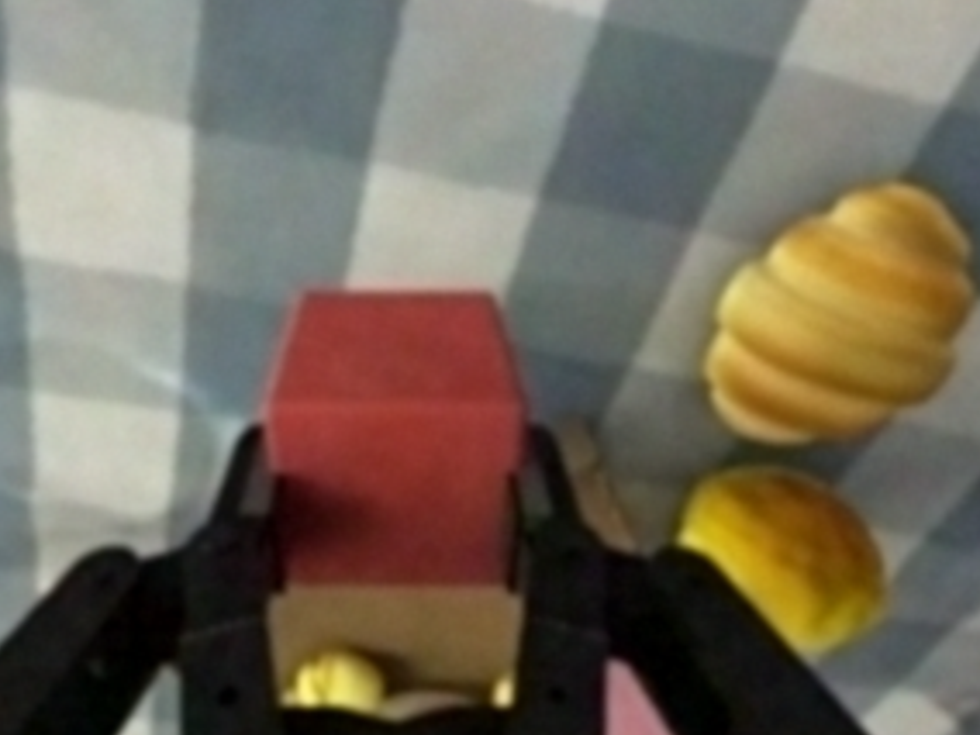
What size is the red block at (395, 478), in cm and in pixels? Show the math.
Actual size ≈ 6.7 cm
Edge pixels: (395, 290), (395, 586)
Size in pixels = 586 − 290 = 296 px
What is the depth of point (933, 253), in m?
0.175
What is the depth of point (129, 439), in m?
0.248
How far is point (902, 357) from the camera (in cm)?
17.8
